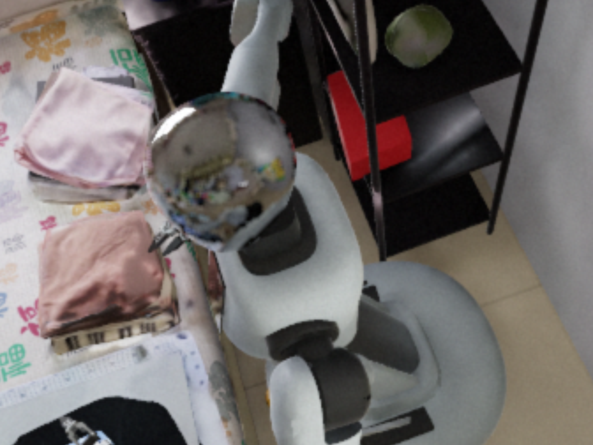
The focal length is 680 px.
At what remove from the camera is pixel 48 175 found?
1.785 m

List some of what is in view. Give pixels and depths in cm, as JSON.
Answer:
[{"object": "striped folded garment", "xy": [138, 329], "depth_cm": 166.6}, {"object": "white dotted cloth", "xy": [219, 444], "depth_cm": 151.3}]

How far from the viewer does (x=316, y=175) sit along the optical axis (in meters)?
0.964

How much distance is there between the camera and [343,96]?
1.751 metres

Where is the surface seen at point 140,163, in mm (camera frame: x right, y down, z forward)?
(-410, -156, 1778)

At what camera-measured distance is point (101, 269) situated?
1690 millimetres

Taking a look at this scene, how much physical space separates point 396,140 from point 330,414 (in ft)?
3.080

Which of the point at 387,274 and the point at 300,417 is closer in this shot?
the point at 300,417

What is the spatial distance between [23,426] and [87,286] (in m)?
0.345

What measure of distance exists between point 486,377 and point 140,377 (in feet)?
2.726

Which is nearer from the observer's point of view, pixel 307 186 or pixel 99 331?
pixel 307 186

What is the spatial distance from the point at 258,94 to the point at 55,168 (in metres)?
0.872

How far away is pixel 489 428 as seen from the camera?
64.83 inches

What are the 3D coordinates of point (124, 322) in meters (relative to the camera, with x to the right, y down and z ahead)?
(-0.420, 0.243, 1.670)

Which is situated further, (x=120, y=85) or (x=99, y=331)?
(x=120, y=85)

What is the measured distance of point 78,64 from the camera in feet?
6.831

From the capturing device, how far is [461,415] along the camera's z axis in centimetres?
163.1

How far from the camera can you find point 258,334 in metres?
0.936
